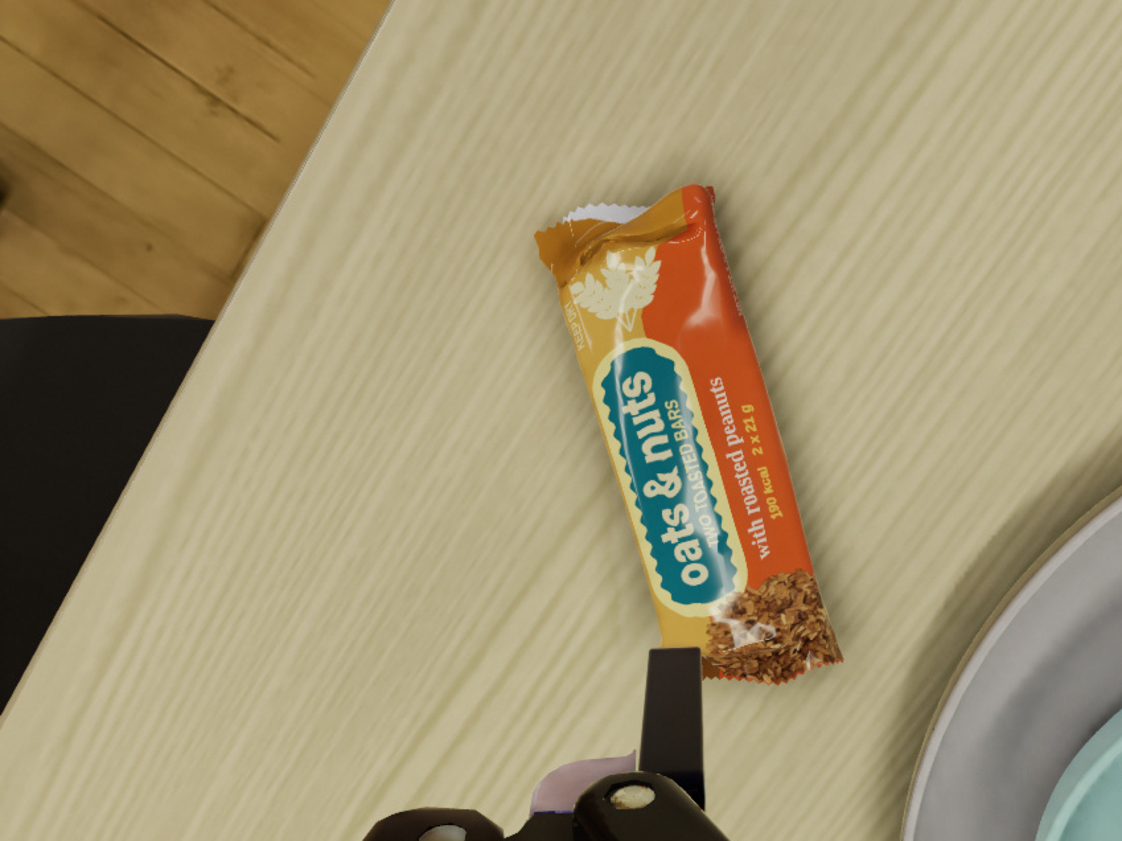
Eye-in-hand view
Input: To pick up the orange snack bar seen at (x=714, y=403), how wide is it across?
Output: About 4.0 centimeters across.
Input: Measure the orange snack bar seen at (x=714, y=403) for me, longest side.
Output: 11.5 centimeters.
